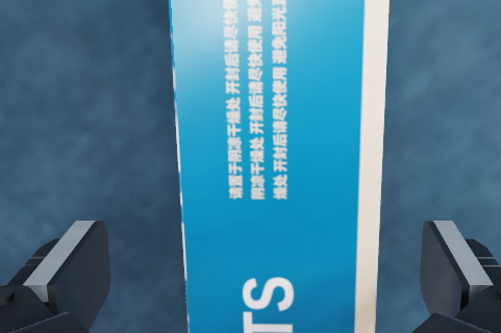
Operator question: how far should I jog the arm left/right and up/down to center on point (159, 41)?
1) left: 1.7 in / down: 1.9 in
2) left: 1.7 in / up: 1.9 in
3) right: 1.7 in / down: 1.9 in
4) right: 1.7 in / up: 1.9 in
2) left: 1.7 in / up: 1.9 in
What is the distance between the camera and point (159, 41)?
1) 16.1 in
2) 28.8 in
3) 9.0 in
3) 9.0 in
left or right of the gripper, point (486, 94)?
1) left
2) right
2) right
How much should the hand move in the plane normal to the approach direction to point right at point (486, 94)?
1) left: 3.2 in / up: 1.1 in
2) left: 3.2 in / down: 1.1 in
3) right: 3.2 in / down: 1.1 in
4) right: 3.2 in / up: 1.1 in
4) right: 3.2 in / up: 1.1 in
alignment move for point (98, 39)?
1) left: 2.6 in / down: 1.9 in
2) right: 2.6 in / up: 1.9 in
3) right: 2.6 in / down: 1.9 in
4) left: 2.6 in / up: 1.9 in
4) left: 2.6 in / up: 1.9 in
